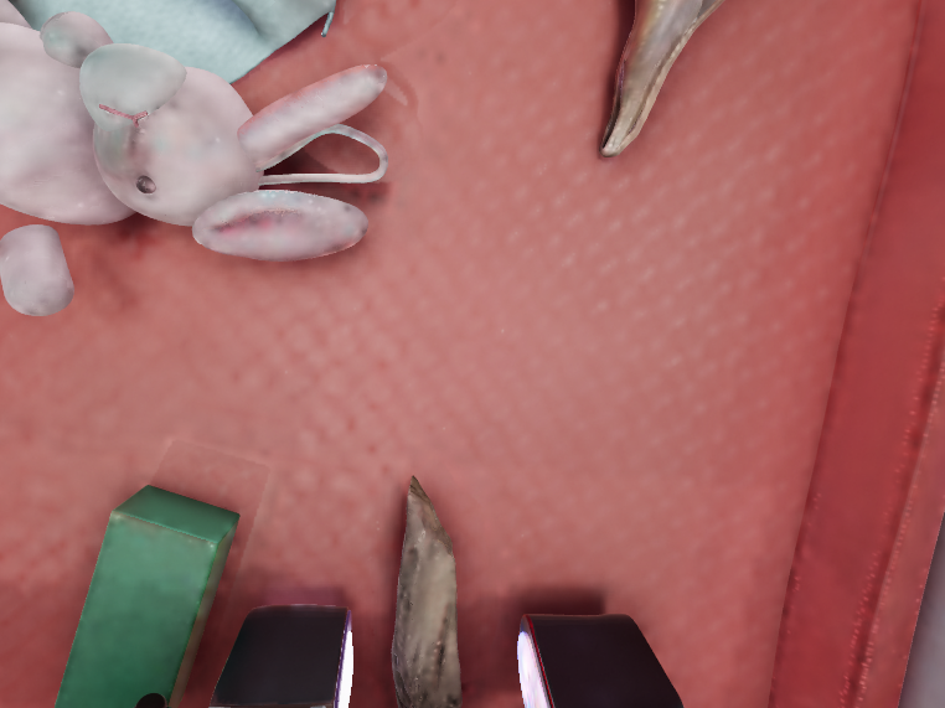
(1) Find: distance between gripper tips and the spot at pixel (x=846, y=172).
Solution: 17.4 centimetres.
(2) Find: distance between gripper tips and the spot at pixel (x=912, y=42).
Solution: 21.0 centimetres.
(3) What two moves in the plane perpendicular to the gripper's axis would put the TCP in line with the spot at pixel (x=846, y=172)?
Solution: Right by 11.4 centimetres, up by 13.1 centimetres.
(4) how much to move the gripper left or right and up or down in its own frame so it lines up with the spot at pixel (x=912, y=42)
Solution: Right by 12.9 centimetres, up by 16.6 centimetres.
